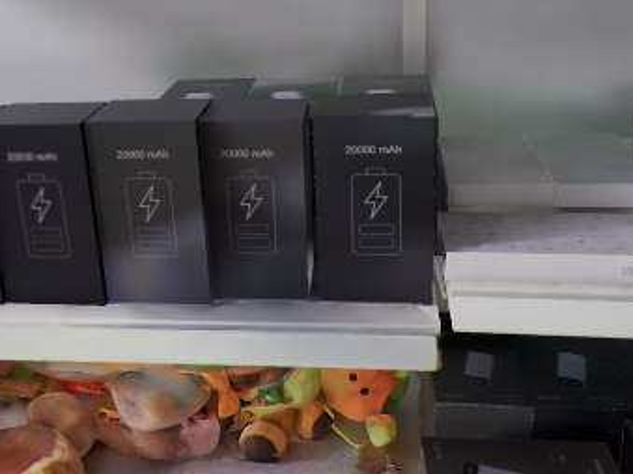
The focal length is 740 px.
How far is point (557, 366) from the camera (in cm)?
82.5
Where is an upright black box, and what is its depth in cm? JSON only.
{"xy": [394, 217], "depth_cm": 62.7}
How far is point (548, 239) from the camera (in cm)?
64.3
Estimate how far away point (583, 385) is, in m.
0.794
